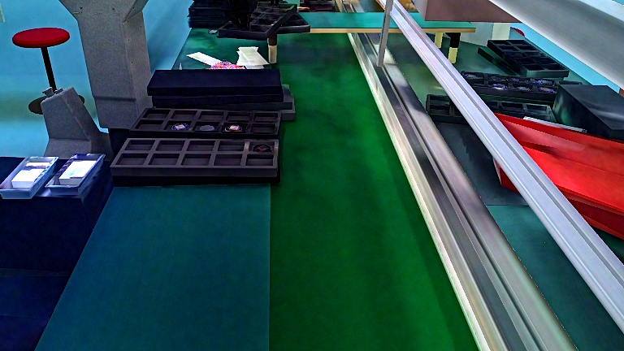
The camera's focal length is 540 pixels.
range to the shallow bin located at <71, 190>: 139 cm.
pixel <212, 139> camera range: 136 cm.
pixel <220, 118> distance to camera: 150 cm.
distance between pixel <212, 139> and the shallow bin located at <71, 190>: 39 cm.
